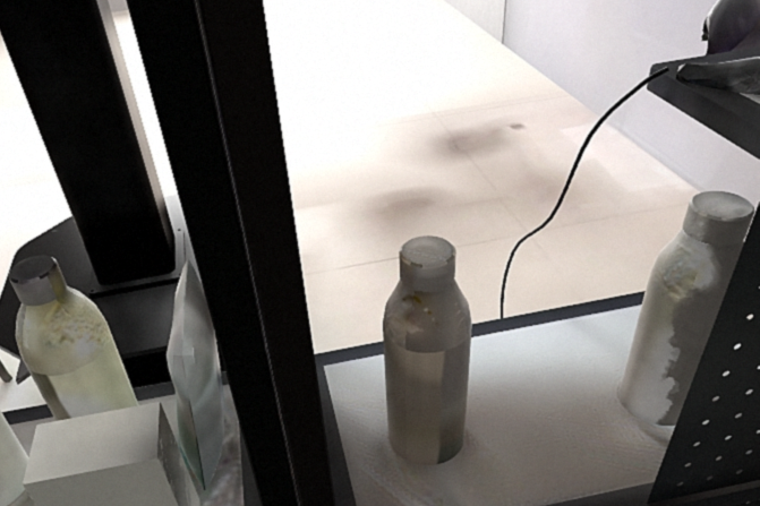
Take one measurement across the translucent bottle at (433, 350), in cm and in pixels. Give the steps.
True size ≈ 7.9 cm
Endpoints: (383, 350), (469, 350)
Size in the image = 469 - 383 = 86 px
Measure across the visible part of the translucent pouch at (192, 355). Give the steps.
True size ≈ 21.7 cm
Endpoints: (181, 276), (210, 482)
Size in the image = sqrt((210 - 181)^2 + (482 - 276)^2) = 208 px
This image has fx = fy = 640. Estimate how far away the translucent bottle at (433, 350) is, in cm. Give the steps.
Distance from the camera = focal length * true size / size in the image = 640 * 7.9 / 86 = 58.8 cm
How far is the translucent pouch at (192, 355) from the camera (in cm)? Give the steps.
Distance from the camera = focal length * true size / size in the image = 640 * 21.7 / 208 = 66.8 cm
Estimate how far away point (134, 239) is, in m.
1.134
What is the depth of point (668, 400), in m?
0.655
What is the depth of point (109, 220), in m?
1.103
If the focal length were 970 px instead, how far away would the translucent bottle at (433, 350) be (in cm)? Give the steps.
Distance from the camera = focal length * true size / size in the image = 970 * 7.9 / 86 = 89.1 cm
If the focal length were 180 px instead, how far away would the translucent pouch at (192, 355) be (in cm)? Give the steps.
Distance from the camera = focal length * true size / size in the image = 180 * 21.7 / 208 = 18.8 cm
